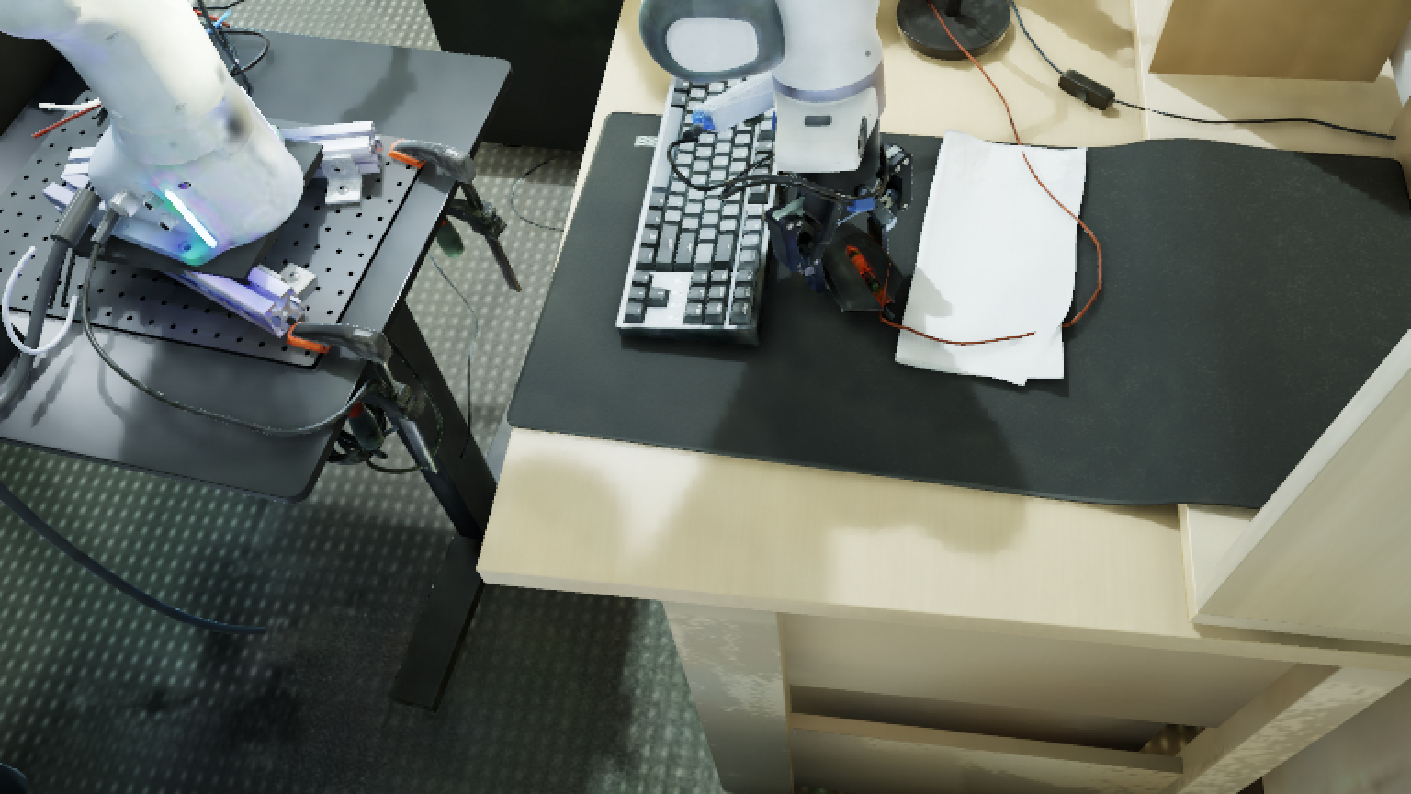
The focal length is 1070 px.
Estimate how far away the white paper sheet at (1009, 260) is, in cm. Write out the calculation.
Physical size ~ 14.4 cm
Edge pixels: (918, 248), (1074, 269)
Size in the image = sqrt((1074 - 918)**2 + (269 - 248)**2) = 157 px
Depth = focal length * physical size / size in the image = 1070 * 14.4 / 157 = 98.1 cm
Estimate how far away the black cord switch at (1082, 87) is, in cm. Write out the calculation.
Physical size ~ 6.2 cm
Edge pixels: (1060, 75), (1113, 104)
Size in the image = sqrt((1113 - 1060)**2 + (104 - 75)**2) = 60 px
Depth = focal length * physical size / size in the image = 1070 * 6.2 / 60 = 110.6 cm
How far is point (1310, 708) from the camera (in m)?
0.936
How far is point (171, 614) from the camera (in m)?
1.385
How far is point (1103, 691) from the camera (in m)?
1.062
